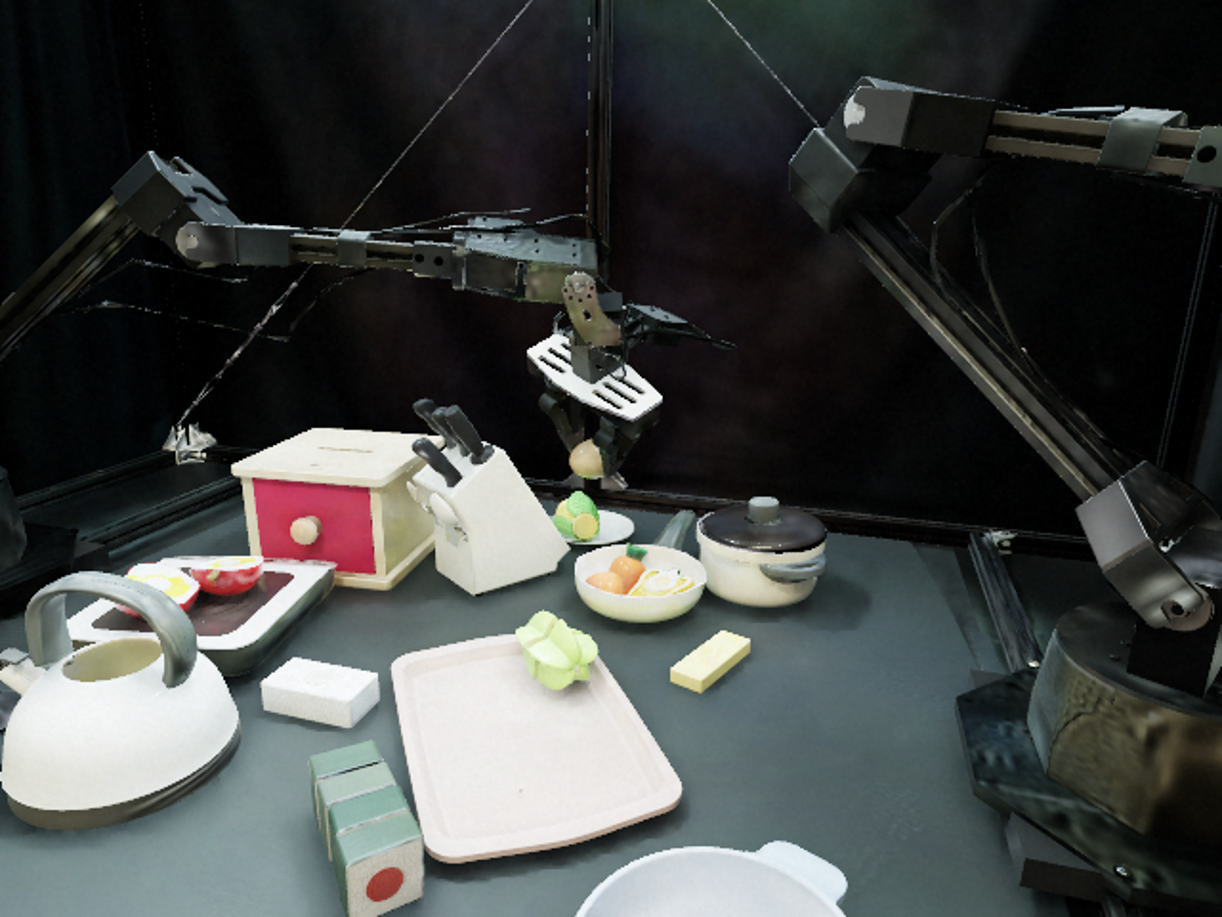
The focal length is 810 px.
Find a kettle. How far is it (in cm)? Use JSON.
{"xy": [84, 721], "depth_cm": 44.8}
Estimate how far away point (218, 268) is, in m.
1.059
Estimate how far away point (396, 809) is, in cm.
41.4
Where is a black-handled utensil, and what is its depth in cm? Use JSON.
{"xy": [466, 426], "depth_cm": 68.3}
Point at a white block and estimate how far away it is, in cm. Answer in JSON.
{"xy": [354, 700], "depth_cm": 54.0}
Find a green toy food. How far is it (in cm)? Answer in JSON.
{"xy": [571, 650], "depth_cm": 57.1}
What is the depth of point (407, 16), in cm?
90.4
